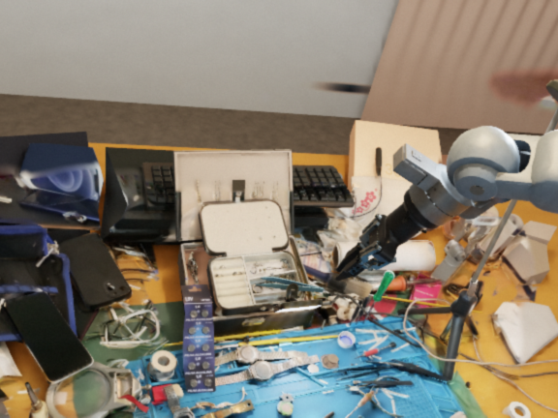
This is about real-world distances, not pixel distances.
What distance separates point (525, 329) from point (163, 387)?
0.716 meters

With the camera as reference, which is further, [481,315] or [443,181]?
[481,315]

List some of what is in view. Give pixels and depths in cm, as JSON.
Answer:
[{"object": "smartphone", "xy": [38, 324], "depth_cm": 91.7}, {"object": "jewellery case", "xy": [253, 231], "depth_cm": 107.0}]

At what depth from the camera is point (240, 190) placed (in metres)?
1.101

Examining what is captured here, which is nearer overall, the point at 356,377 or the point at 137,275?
the point at 356,377

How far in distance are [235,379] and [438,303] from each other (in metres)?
0.476

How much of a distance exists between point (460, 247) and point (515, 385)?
1.097 feet

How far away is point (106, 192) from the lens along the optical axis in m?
1.259

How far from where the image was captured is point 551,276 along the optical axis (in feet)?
4.439

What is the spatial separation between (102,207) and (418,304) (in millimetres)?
680

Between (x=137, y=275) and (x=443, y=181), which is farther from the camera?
(x=137, y=275)

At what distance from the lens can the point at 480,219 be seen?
1.219 m

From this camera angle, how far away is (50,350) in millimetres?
894

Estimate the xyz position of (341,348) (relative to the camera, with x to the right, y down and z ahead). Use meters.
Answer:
(0.113, 0.253, 1.059)

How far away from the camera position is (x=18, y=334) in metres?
0.899

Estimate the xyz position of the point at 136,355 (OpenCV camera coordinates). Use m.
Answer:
(-0.235, 0.242, 0.964)

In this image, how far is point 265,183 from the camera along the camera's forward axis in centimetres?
111.7

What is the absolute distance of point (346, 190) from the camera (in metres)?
1.230
